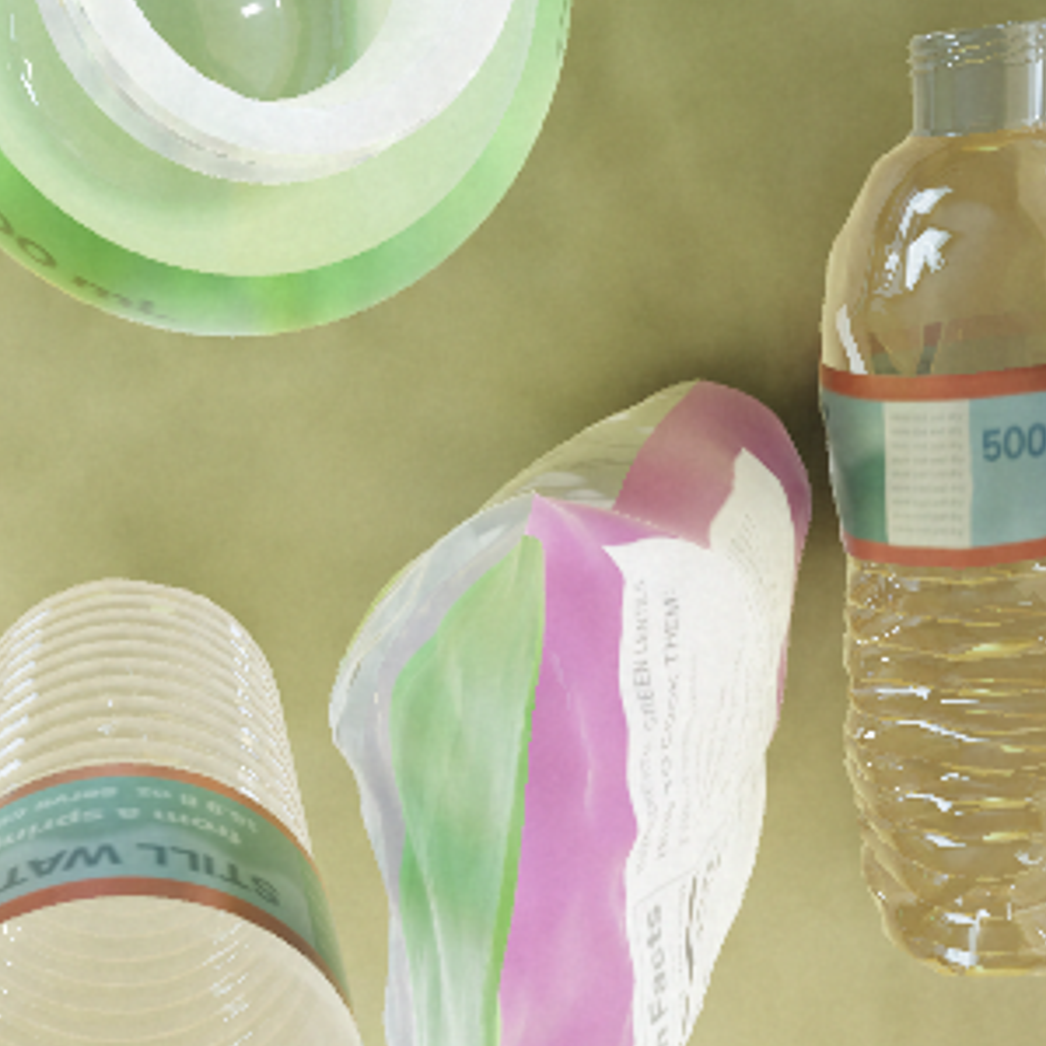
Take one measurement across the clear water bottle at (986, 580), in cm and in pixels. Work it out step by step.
Actual size ≈ 18.4 cm
Edges: (986, 24), (986, 975)
Apparent size = 975 - 24 = 951 px
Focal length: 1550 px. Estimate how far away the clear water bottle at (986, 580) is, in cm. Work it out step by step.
Distance = focal length × actual size / apparent size = 1550 × 18.4 / 951 = 30.0 cm
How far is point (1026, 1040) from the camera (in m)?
0.39
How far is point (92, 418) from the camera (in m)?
0.30
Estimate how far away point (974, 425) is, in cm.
28.0
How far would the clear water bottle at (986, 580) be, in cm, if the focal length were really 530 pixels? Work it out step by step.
Distance = focal length × actual size / apparent size = 530 × 18.4 / 951 = 10.3 cm
